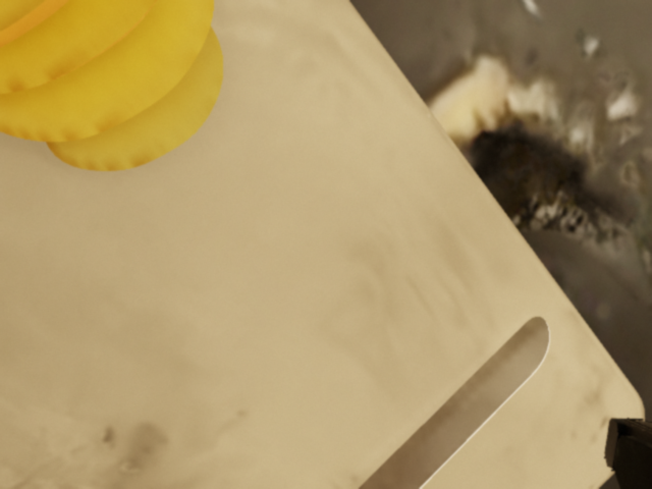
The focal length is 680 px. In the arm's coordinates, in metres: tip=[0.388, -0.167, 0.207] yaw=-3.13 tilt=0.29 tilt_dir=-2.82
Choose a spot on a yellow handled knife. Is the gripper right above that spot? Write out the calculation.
Yellow handled knife: pixel (523, 343)
Where the gripper would land: (175, 230)
Gap right in the picture: about 0.104 m
Gap up in the picture: about -0.042 m
Picture right, in the arm's axes = (cos(yaw), sin(yaw)) = (cos(-3.13), sin(-3.13)) = (-1.000, -0.012)
Picture up, in the arm's axes = (-sin(yaw), cos(yaw)) = (0.012, -1.000)
Move = gap right * picture right + gap up * picture up = 0.104 * (-1.000, -0.012) + (-0.042) * (0.012, -1.000) = (-0.105, 0.041) m
New position = tip + move = (0.388, -0.167) + (-0.105, 0.041) = (0.283, -0.126) m
Distance to move = sqrt((-0.105)^2 + 0.041^2) = 0.113 m
Lined up (within 0.02 m)? 0.113 >= 0.02, so no
